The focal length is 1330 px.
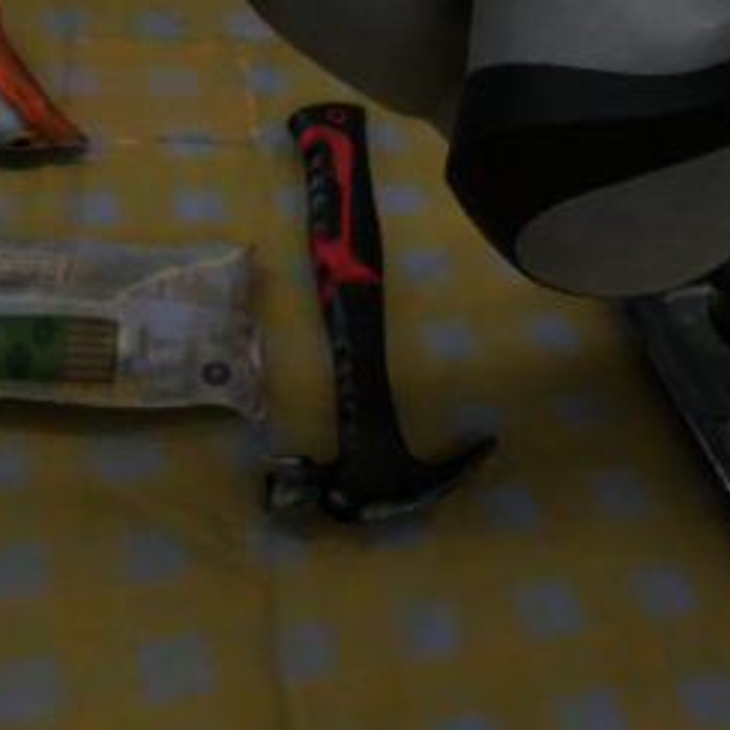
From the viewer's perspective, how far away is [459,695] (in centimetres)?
53.2

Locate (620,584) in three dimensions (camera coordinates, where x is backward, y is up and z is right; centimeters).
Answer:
(-58.0, -9.6, 11.2)

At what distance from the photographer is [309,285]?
26.50 inches

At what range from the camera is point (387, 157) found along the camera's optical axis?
0.752 meters

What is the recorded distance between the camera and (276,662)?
1.735 ft

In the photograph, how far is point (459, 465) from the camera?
0.592 metres

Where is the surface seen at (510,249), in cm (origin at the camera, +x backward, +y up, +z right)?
(-39.0, 3.4, 4.3)

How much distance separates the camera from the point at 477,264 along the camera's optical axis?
2.310 feet

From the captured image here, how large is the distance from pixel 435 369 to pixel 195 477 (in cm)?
13.5

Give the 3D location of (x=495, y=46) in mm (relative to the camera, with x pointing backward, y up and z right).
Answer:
(-382, 92, 38)

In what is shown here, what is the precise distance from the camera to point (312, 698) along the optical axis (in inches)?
20.51

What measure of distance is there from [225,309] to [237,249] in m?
0.045

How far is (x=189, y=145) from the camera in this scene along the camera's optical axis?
2.399 feet

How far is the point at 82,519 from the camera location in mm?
559
